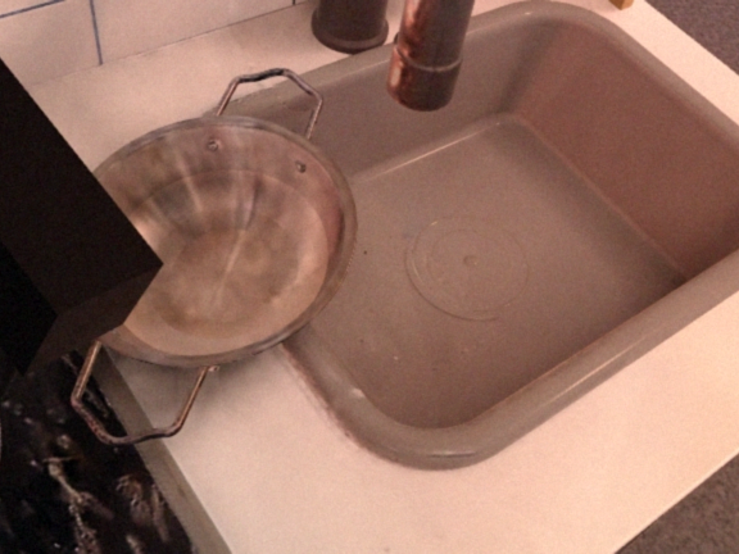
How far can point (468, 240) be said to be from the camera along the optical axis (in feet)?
1.375

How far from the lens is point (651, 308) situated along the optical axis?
1.050 ft

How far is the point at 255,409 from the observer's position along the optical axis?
0.917ft

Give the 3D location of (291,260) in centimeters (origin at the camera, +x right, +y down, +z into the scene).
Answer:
(-2.8, -0.6, 30.3)

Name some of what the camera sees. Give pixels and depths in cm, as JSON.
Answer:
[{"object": "silver metal pan", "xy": [223, 249], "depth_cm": 30.8}]

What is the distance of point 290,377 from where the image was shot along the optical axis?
28.8 centimetres

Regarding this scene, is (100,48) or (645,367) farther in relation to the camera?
(100,48)

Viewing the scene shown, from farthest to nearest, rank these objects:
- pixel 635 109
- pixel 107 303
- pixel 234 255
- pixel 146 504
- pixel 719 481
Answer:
pixel 719 481 > pixel 635 109 > pixel 234 255 > pixel 146 504 > pixel 107 303

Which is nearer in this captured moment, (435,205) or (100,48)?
(100,48)

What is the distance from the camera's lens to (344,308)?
1.264 feet

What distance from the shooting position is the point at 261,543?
0.832 ft

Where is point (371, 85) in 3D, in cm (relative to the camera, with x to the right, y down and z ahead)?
(0.1, -8.8, 38.8)

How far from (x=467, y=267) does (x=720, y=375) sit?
0.134 m

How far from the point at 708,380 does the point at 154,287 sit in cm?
20.4

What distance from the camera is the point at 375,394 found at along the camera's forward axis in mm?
361

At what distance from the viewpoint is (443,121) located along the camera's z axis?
0.443 metres

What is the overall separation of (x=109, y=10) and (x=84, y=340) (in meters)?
0.217

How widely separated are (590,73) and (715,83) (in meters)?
0.060
